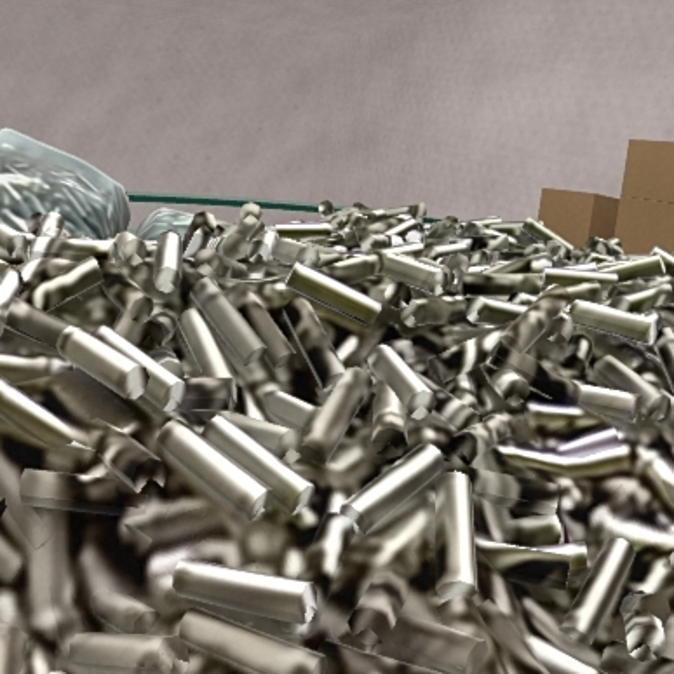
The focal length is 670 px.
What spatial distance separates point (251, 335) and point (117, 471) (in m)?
0.037

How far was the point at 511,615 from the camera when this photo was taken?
7.6 centimetres

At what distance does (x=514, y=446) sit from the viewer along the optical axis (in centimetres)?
10.4

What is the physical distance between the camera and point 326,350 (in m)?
0.109

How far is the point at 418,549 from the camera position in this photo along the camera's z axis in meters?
0.081

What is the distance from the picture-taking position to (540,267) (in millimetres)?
157

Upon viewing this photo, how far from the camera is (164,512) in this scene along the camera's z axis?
0.268ft

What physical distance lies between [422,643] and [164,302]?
0.238ft

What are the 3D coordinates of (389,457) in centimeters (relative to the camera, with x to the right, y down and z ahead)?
(0.7, 1.7, 9.2)

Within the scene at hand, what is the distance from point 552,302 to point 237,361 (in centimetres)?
5.6

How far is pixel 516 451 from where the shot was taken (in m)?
0.102

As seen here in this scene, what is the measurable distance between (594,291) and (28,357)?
0.111m

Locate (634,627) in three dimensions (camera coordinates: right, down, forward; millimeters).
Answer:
(34, 34, 67)

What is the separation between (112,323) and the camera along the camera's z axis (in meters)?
0.111

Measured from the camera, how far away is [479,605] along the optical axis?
7.4 cm

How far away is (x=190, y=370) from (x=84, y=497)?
32mm

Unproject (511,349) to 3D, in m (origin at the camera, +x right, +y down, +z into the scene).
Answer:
(0.029, 0.002, 0.109)

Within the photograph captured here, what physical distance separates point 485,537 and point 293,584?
0.030m
